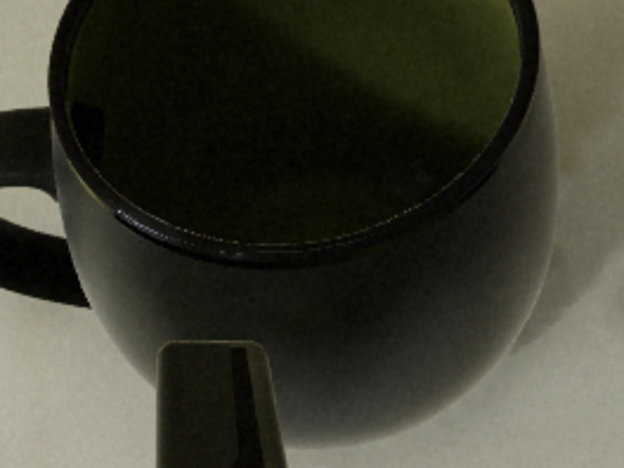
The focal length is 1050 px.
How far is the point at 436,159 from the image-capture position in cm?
28.0

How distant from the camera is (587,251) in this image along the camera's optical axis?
0.953 feet

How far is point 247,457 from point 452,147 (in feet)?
0.635

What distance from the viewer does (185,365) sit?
0.323 ft

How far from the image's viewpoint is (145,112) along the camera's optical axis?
0.259 meters

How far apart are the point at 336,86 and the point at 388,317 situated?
0.359ft

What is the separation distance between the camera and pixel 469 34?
23.7 cm

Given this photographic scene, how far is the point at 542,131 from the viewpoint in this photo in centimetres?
18.9

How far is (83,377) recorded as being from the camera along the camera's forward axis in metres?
0.280

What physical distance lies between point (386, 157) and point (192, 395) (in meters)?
0.198

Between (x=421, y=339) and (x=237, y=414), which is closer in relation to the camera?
(x=237, y=414)

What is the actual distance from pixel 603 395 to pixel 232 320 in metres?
0.126

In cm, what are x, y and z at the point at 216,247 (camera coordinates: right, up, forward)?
(-1.5, -0.2, 16.8)

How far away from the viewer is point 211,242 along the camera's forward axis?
0.168m

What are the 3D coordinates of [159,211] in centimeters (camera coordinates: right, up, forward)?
(-4.0, 0.6, 27.7)

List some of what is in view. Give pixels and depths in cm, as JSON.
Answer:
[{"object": "black mug", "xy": [332, 117], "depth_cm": 28.6}]
